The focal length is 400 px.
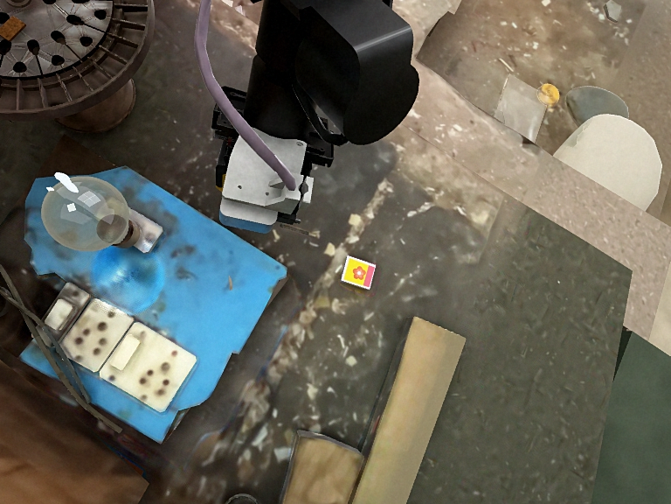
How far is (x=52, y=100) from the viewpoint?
0.30m

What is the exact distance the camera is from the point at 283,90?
0.958 ft

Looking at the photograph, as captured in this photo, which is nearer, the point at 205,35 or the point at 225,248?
the point at 205,35

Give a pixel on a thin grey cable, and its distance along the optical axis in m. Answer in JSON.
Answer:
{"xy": [31, 324], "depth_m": 0.323}

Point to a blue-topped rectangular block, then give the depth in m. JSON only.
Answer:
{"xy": [154, 258], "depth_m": 0.371}

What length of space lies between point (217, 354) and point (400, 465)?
21.2cm

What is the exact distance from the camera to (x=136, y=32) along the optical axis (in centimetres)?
32.3

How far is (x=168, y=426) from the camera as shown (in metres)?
0.35

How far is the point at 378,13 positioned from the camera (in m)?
0.22

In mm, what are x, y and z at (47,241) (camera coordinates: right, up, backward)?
(-258, 9, -360)

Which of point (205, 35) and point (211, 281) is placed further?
point (211, 281)

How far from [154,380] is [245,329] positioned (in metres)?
0.09

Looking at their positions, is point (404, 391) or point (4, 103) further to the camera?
point (404, 391)

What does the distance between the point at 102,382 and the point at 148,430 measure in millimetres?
58

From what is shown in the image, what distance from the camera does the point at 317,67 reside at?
9.44 inches

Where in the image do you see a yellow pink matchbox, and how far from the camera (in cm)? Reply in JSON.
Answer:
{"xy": [360, 278], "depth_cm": 44.4}

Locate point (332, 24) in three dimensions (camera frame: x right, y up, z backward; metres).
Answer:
(-0.002, 0.121, -0.214)

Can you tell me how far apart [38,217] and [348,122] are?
0.30 meters

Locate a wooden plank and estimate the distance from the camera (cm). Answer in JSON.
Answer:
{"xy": [403, 408], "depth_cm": 41.2}

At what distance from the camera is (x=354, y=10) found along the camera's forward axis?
0.22 metres

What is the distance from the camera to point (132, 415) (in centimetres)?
35.2
